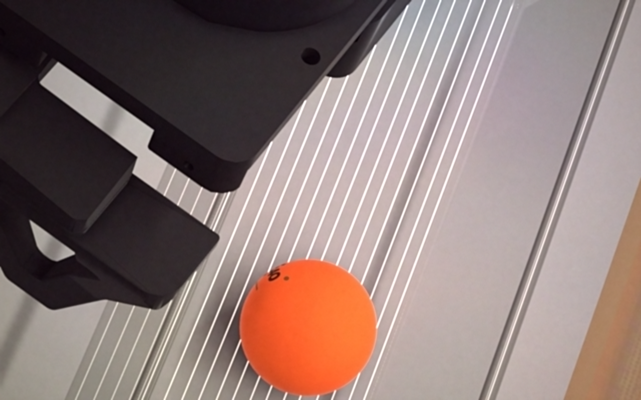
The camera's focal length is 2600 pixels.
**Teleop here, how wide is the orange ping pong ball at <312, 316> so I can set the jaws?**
Around 40 mm.

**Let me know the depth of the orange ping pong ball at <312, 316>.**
Around 750 mm.

